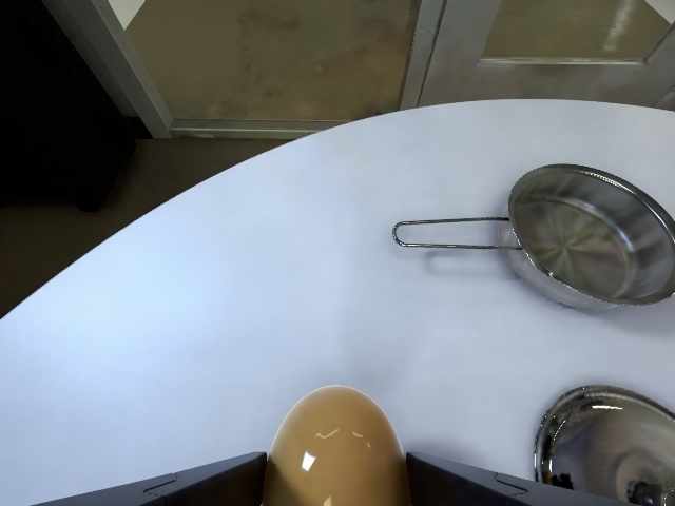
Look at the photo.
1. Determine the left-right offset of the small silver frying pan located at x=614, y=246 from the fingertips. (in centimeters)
18.6 cm to the right.
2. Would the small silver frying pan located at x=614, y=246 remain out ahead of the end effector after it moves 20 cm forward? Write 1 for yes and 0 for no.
0
